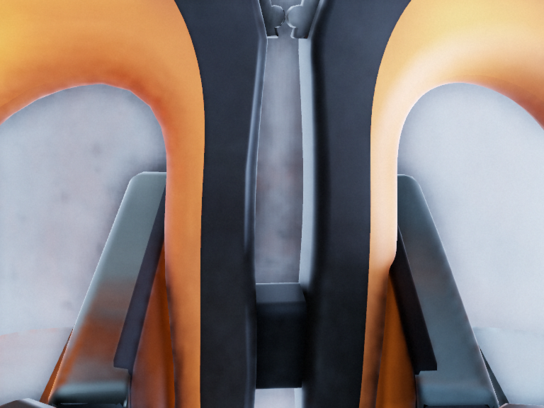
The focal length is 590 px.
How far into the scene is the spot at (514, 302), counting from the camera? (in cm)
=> I'd say 9.1 cm.
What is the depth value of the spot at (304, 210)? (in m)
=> Approximately 0.067 m.
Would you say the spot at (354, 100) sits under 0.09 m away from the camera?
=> Yes.
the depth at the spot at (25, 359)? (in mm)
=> Its depth is about 55 mm.
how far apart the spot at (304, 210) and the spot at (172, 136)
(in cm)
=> About 1.8 cm apart.
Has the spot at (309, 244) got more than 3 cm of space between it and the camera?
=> Yes.
